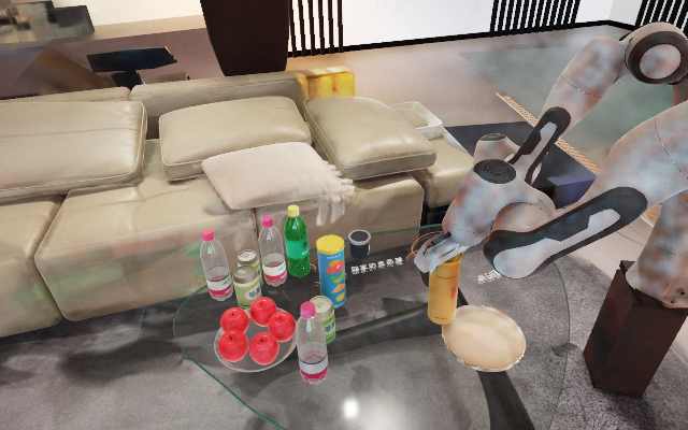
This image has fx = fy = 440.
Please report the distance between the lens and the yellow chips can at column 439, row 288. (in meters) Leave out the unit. 1.00
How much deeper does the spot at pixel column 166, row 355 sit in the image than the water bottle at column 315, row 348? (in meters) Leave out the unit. 0.62
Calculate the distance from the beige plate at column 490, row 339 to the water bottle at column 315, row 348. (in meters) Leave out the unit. 0.45
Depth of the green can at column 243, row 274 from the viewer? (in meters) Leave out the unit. 1.14
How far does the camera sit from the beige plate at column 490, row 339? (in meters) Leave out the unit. 1.07
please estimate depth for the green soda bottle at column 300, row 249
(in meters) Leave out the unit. 1.22
